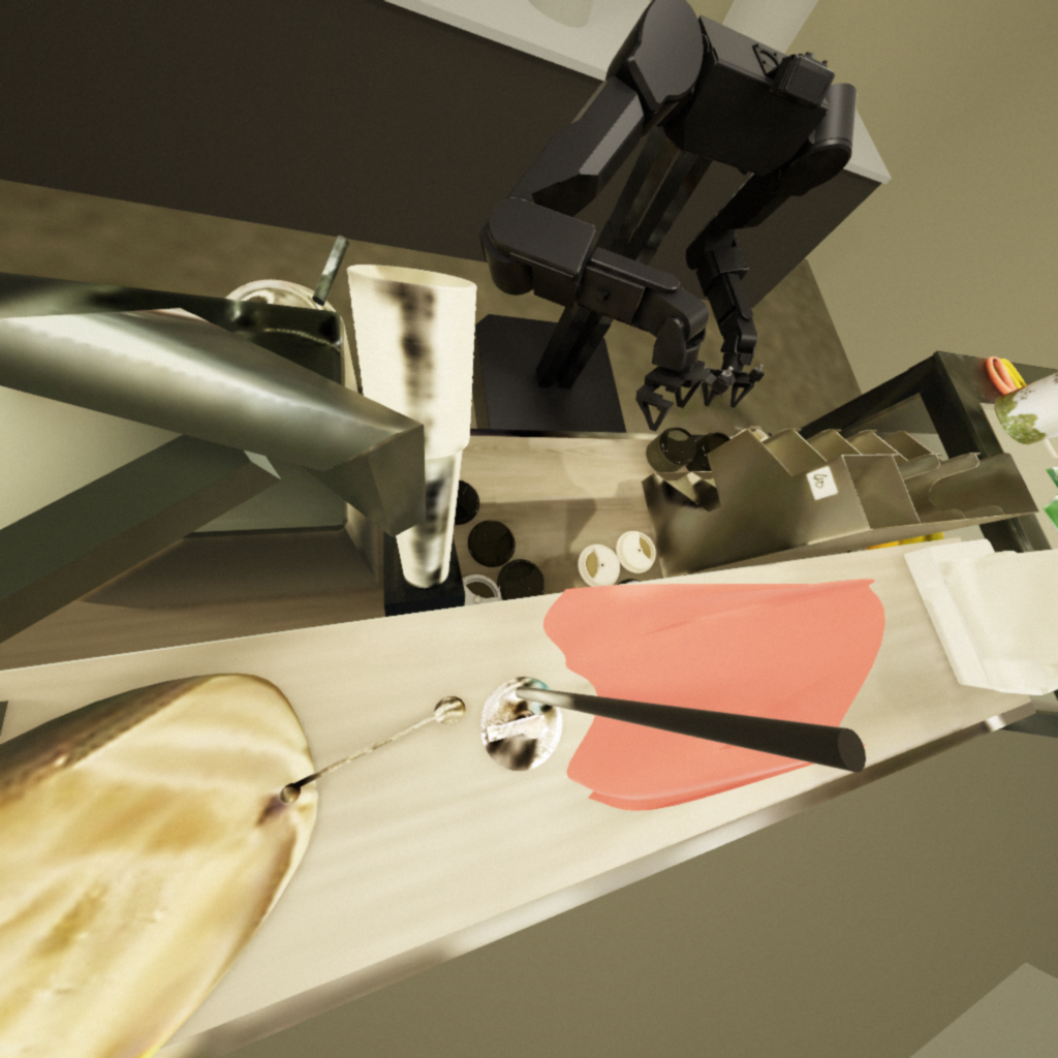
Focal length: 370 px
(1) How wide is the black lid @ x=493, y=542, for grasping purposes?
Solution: 9.0 centimeters
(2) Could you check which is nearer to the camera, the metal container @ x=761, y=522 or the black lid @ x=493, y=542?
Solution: the metal container
